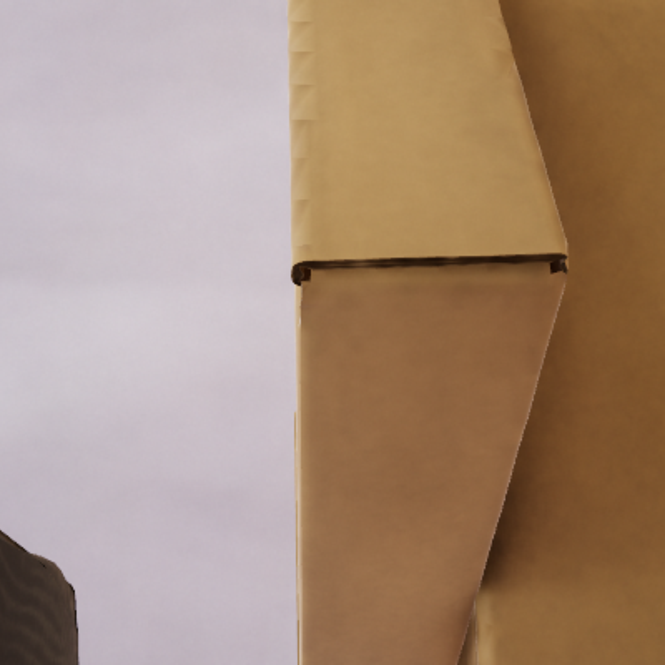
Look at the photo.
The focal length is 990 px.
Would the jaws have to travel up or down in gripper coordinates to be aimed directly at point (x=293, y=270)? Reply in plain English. To aim directly at point (x=293, y=270), the end effector must shift, in its own frame, up.
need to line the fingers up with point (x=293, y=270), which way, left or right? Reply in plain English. To line up with point (x=293, y=270), the gripper must shift left.
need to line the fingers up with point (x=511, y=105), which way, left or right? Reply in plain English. To line up with point (x=511, y=105), the gripper must shift right.
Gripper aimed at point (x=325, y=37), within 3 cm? no
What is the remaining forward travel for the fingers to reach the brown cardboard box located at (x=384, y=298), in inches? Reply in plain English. In the gripper's forward direction, the gap from the tips to the brown cardboard box located at (x=384, y=298) measures 1.1 in.
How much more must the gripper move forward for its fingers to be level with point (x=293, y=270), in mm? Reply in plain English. The axial distance from the jaws to point (x=293, y=270) is 28 mm.
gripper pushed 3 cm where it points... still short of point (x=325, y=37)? yes
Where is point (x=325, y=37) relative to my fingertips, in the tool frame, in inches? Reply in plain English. Measured from the fingertips in gripper coordinates, point (x=325, y=37) lies 0.4 in left, 1.8 in up and 2.5 in forward.
